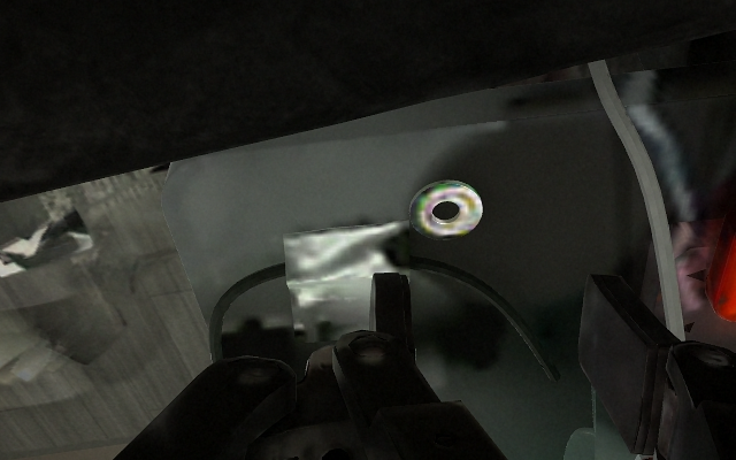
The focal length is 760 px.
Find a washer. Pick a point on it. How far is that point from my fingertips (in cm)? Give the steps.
Where the fingertips would meet: at (488, 319), depth ≈ 17.2 cm
Washer: at (447, 231), depth ≈ 24.1 cm
Forward = object depth − fingertip depth = 24.1 − 17.2 = 6.9 cm
Right of the fingertips ≈ -0.2 cm
Down from the fingertips ≈ -2.0 cm
Total distance = √(forward² + right² + down²) = √(6.9² + (-0.2)² + (-2.0)²) = 7.2 cm
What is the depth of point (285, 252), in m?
0.244
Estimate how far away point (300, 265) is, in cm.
24.5
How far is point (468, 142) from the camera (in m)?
0.222
